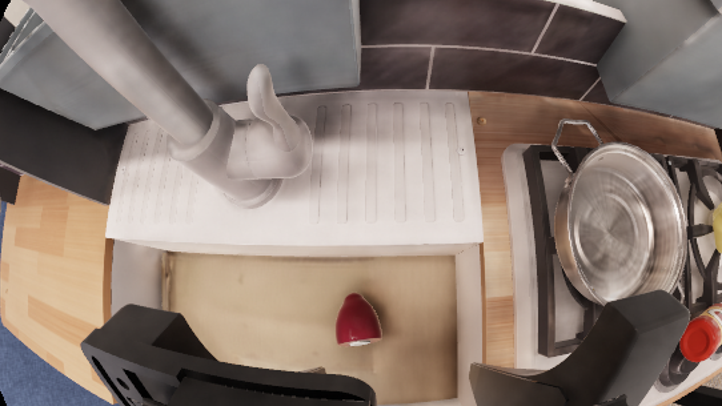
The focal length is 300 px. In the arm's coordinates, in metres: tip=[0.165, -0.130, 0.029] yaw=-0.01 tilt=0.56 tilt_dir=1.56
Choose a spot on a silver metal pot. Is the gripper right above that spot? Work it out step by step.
Silver metal pot: pixel (642, 214)
Going straight down, the gripper lands at: (398, 333)
Gap right in the picture ~ 0.165 m
Gap up in the picture ~ 0.078 m
Picture right, in the arm's axes = (cos(yaw), sin(yaw)) = (cos(-0.01), sin(-0.01)) = (1.000, -0.010)
Picture up, in the arm's axes = (-sin(yaw), cos(yaw)) = (0.010, 1.000)
Move = gap right * picture right + gap up * picture up = 0.165 * (1.000, -0.010) + 0.078 * (0.010, 1.000) = (0.166, 0.076) m
Target = tip + move = (0.165, -0.130) + (0.166, 0.076) = (0.331, -0.054) m
Length of the move = sqrt(0.166**2 + 0.076**2) = 0.183 m
Lined up (within 0.02 m)? 0.183 >= 0.02, so no
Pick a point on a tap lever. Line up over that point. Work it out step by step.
Tap lever: pixel (276, 144)
Going straight down, the gripper lands at: (398, 333)
Gap right in the picture ~ -0.057 m
Gap up in the picture ~ 0.115 m
Picture right, in the arm's axes = (cos(yaw), sin(yaw)) = (cos(-0.01), sin(-0.01)) = (1.000, -0.010)
Picture up, in the arm's axes = (-sin(yaw), cos(yaw)) = (0.010, 1.000)
Move = gap right * picture right + gap up * picture up = -0.057 * (1.000, -0.010) + 0.115 * (0.010, 1.000) = (-0.056, 0.116) m
Target = tip + move = (0.165, -0.130) + (-0.056, 0.116) = (0.109, -0.014) m
Length of the move = sqrt((-0.056)**2 + 0.116**2) = 0.129 m
Already lined up (within 0.02 m)? 0.129 >= 0.02, so no
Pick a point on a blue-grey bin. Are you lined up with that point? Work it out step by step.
Blue-grey bin: pixel (650, 64)
Going straight down, the gripper lands at: (398, 333)
Gap right in the picture ~ 0.143 m
Gap up in the picture ~ 0.148 m
Picture right, in the arm's axes = (cos(yaw), sin(yaw)) = (cos(-0.01), sin(-0.01)) = (1.000, -0.010)
Picture up, in the arm's axes = (-sin(yaw), cos(yaw)) = (0.010, 1.000)
Move = gap right * picture right + gap up * picture up = 0.143 * (1.000, -0.010) + 0.148 * (0.010, 1.000) = (0.144, 0.147) m
Target = tip + move = (0.165, -0.130) + (0.144, 0.147) = (0.309, 0.017) m
Length of the move = sqrt(0.144**2 + 0.147**2) = 0.206 m
Lined up (within 0.02 m)? 0.206 >= 0.02, so no
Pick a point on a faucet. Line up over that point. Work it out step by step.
Faucet: pixel (189, 115)
Going straight down, the gripper lands at: (398, 333)
Gap right in the picture ~ -0.090 m
Gap up in the picture ~ 0.119 m
Picture right, in the arm's axes = (cos(yaw), sin(yaw)) = (cos(-0.01), sin(-0.01)) = (1.000, -0.010)
Picture up, in the arm's axes = (-sin(yaw), cos(yaw)) = (0.010, 1.000)
Move = gap right * picture right + gap up * picture up = -0.090 * (1.000, -0.010) + 0.119 * (0.010, 1.000) = (-0.089, 0.120) m
Target = tip + move = (0.165, -0.130) + (-0.089, 0.120) = (0.076, -0.010) m
Length of the move = sqrt((-0.089)**2 + 0.120**2) = 0.149 m
Already lined up (within 0.02 m)? 0.149 >= 0.02, so no
